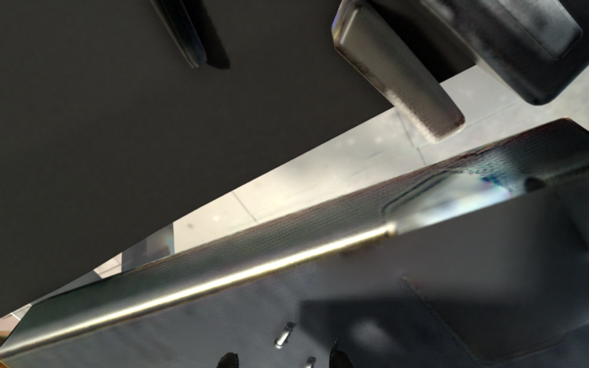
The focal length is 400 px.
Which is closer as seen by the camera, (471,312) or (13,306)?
(471,312)

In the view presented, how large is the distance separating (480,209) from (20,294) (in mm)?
178

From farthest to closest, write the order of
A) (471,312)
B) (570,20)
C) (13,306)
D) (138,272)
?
(13,306) > (138,272) > (471,312) > (570,20)

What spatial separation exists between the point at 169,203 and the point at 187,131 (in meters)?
0.029

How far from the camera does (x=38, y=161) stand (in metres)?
0.132

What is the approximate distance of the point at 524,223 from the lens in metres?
0.105

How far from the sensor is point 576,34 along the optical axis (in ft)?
0.238

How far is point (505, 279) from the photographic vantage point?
11.5cm

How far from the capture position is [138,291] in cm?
13.7

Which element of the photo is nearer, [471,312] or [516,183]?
[516,183]

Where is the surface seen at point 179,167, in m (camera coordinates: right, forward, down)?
(-0.038, 0.131, -0.005)

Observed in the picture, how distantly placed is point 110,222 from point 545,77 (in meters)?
0.138

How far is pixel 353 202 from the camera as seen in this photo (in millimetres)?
125

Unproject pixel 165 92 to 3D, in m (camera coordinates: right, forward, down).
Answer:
(-0.038, 0.118, -0.027)

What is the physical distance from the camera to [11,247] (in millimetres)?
152

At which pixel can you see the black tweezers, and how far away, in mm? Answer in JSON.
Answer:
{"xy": [177, 18], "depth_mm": 98}

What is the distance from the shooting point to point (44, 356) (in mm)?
143

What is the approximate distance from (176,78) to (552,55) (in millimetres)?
93
